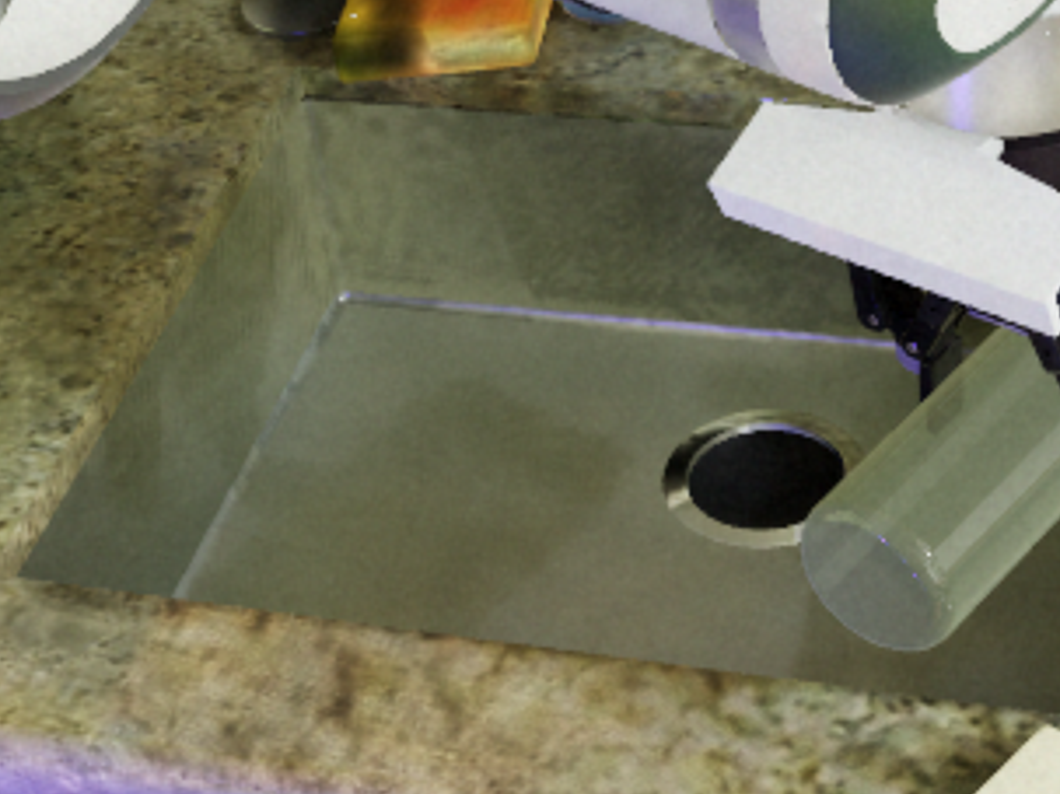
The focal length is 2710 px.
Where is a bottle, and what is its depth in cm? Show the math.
Position in the image: (998, 421)
Edge pixels: (889, 434), (1015, 563)
Span in pixels = sqrt((1015 - 889)^2 + (563 - 434)^2) = 180 px
True span: about 6.7 cm
Depth = focal length * true span / span in pixels = 2710 * 6.7 / 180 = 100.9 cm
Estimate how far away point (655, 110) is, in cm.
138.4
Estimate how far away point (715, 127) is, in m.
1.379
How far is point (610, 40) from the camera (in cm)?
141.5
